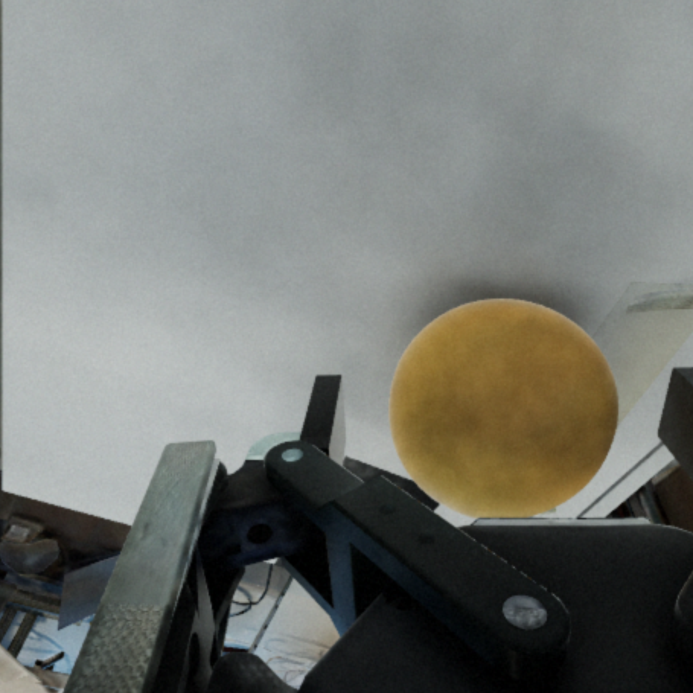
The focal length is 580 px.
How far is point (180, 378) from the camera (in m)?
0.210
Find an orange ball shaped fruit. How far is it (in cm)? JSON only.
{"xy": [510, 375], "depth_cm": 14.0}
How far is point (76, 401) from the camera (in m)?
0.220
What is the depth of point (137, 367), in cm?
20.7
